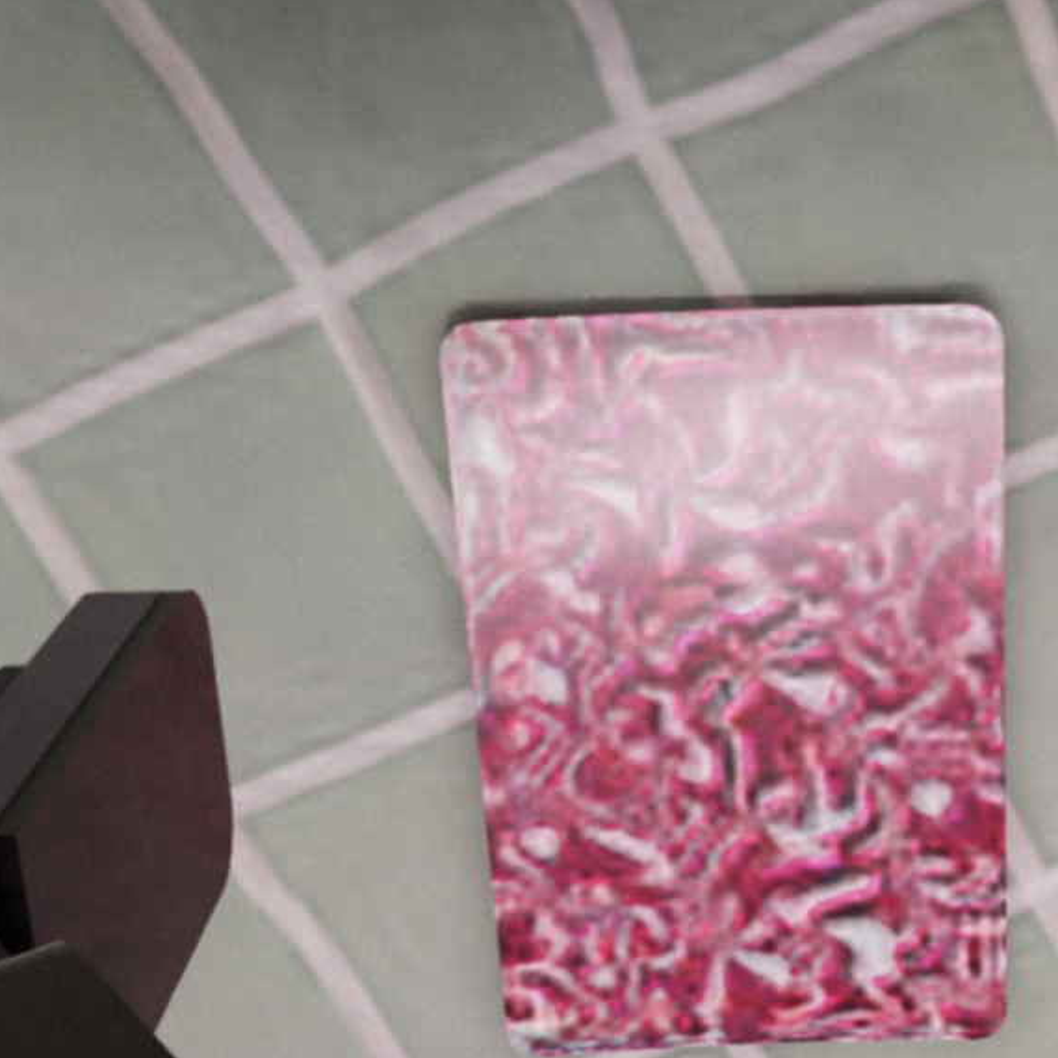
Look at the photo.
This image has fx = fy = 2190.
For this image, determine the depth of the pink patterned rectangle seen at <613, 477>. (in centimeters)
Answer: 22.6 centimeters.
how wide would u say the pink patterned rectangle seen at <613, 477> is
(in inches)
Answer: 2.2 inches.
